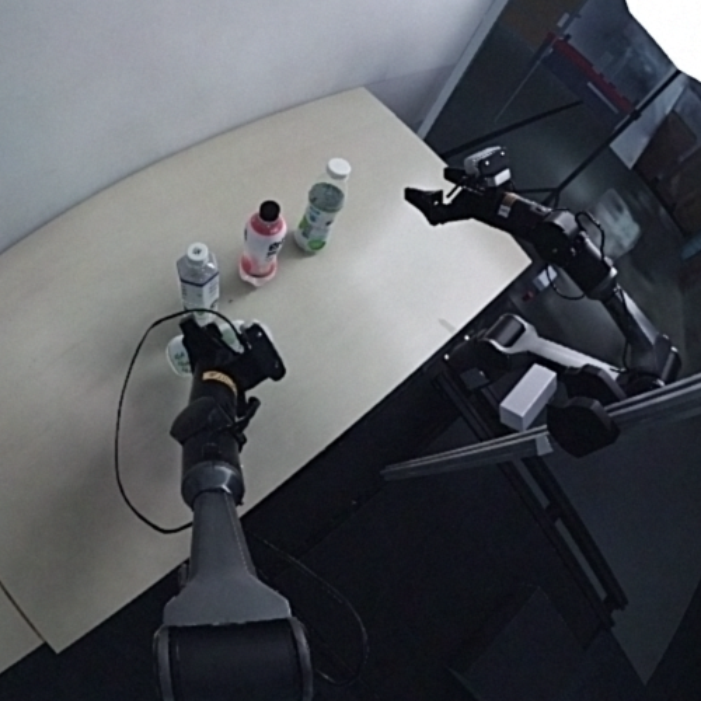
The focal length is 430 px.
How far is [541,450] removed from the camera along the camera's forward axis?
1.239 feet

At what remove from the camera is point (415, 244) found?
93.7 centimetres

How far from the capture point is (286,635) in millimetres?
216

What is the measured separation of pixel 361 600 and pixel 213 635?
53.5cm

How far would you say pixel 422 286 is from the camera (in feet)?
2.96

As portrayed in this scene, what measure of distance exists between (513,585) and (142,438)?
0.78m

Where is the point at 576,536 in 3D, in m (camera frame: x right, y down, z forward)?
(0.546, 0.428, 0.853)

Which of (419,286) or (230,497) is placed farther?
(419,286)

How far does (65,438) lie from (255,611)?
0.55 metres

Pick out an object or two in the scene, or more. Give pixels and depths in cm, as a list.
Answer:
- clear bottle (195, 278): 56.8 cm

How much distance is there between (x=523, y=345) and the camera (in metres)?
0.68

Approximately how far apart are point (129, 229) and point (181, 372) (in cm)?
34.8

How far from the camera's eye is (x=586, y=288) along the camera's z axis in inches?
20.22

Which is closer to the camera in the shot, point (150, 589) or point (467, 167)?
point (467, 167)

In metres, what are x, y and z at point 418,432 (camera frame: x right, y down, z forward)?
(0.139, 0.165, 0.853)

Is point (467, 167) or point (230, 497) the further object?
point (467, 167)

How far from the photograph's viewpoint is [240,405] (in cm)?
58.2

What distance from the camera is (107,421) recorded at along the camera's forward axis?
62.2 centimetres
